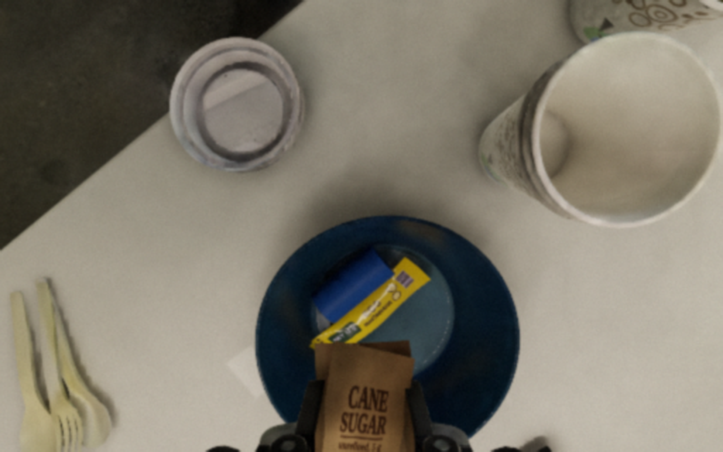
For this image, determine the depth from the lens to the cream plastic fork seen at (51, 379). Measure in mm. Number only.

321

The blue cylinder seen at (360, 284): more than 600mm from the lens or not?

no

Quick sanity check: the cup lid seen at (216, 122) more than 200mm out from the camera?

yes

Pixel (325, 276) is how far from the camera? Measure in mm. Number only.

324

